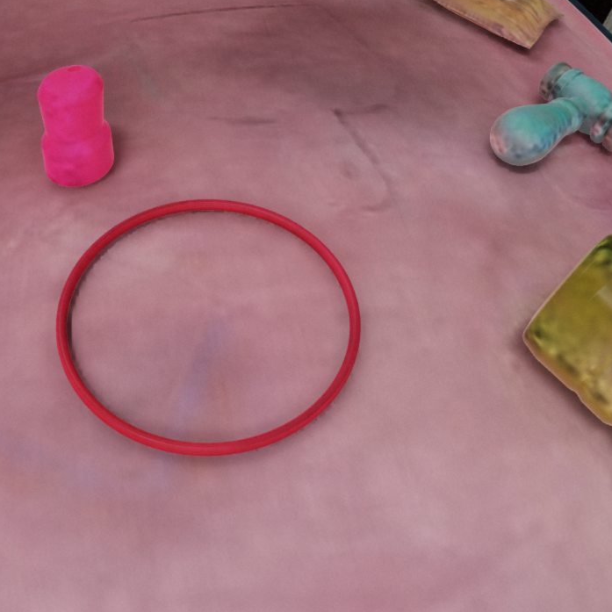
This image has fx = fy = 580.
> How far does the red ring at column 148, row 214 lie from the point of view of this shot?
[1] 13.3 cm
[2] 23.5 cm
[2] 23.5 cm
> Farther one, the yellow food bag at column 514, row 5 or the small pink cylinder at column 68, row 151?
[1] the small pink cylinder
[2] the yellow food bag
[2] the yellow food bag
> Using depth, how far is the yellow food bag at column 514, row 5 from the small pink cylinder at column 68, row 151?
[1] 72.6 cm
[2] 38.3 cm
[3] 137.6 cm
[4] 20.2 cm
[2] 38.3 cm
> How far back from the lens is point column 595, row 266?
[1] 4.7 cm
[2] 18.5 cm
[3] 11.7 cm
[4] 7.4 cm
[2] 18.5 cm
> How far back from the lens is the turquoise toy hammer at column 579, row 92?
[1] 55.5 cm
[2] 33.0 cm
[2] 33.0 cm
